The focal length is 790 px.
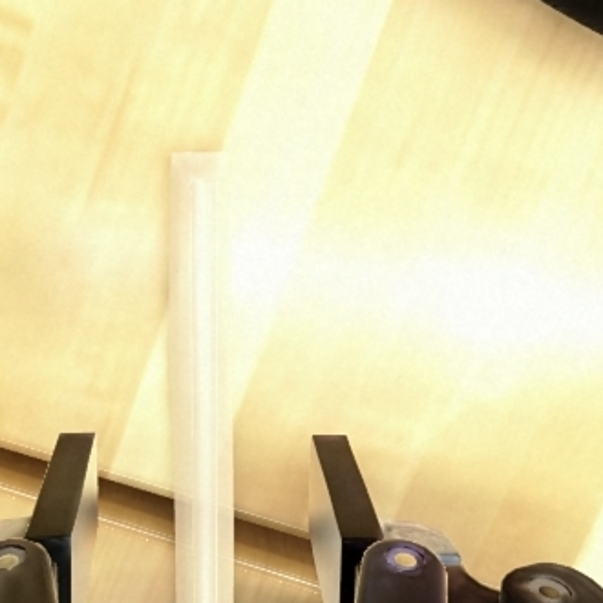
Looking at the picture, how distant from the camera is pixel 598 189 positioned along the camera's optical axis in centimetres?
20.7

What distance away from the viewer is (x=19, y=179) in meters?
0.187

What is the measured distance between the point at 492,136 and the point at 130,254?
94 millimetres

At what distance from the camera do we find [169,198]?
0.635ft

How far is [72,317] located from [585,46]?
5.62 inches

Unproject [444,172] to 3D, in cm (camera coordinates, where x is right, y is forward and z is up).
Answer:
(3.5, 20.1, 3.2)

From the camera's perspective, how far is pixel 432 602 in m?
0.113

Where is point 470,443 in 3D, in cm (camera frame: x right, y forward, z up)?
(4.4, 22.6, -3.7)

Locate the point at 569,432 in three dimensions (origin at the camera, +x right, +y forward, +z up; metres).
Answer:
(0.071, 0.228, -0.034)

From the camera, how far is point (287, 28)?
0.184 meters

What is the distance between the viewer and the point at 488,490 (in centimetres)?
23.2

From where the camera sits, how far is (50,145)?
18.5 centimetres

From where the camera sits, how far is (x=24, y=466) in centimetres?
22.1

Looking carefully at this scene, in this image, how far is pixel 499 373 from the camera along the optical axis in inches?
8.67

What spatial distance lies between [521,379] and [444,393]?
0.067 ft
